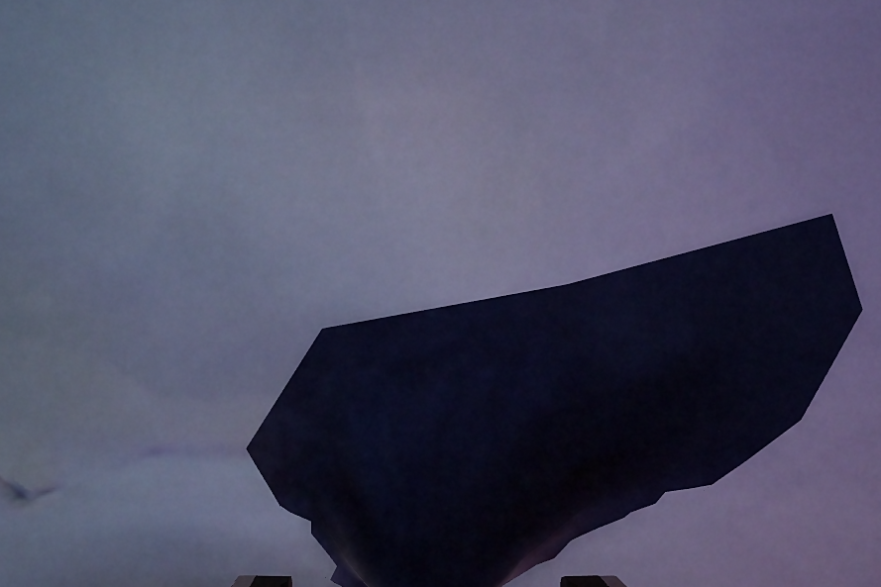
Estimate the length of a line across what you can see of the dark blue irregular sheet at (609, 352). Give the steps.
Physical span ≈ 20.0 cm
Edge pixels: (311, 525), (835, 223)
Apparent span = √((835 − 311)² + (525 − 223)²) = 605 px
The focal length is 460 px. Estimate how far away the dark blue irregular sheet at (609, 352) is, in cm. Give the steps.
Distance from the camera = focal length × physical span / apparent span = 460 × 20.0 / 605 = 15.2 cm
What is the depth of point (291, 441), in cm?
17.0
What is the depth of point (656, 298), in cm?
15.0
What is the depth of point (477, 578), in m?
0.153
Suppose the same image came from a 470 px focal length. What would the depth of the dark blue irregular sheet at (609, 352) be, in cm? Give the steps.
Distance from the camera = focal length × physical span / apparent span = 470 × 20.0 / 605 = 15.5 cm
